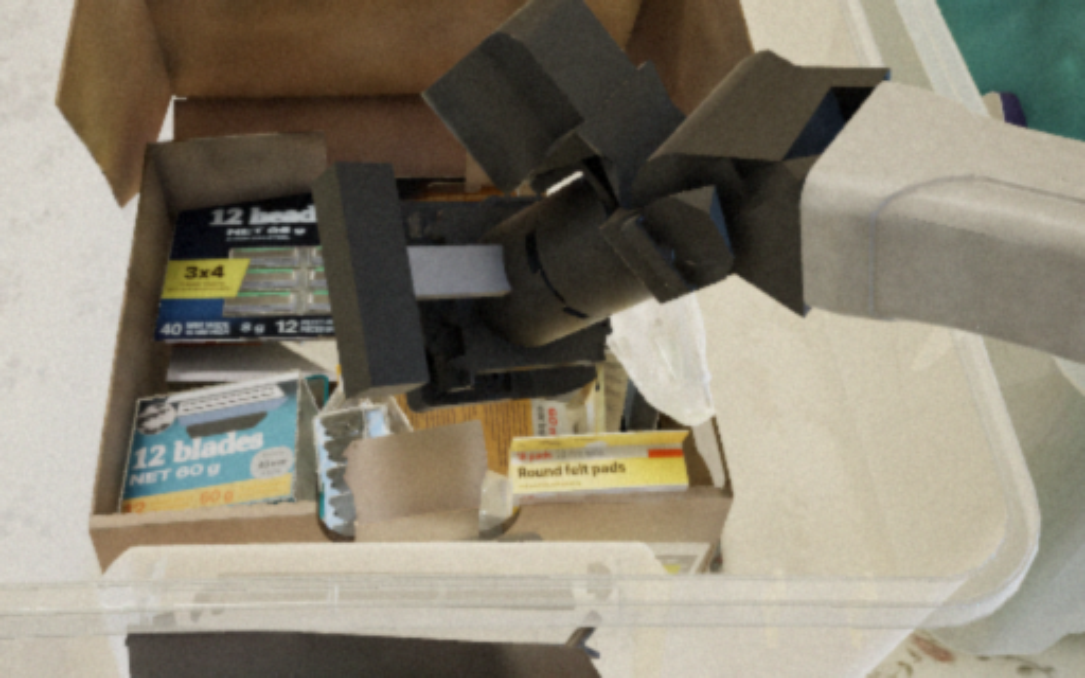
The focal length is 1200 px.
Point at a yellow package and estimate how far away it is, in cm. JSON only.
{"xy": [598, 473], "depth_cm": 54.4}
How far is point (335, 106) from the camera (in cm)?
76.4
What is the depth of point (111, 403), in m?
0.556
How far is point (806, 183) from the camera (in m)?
0.365
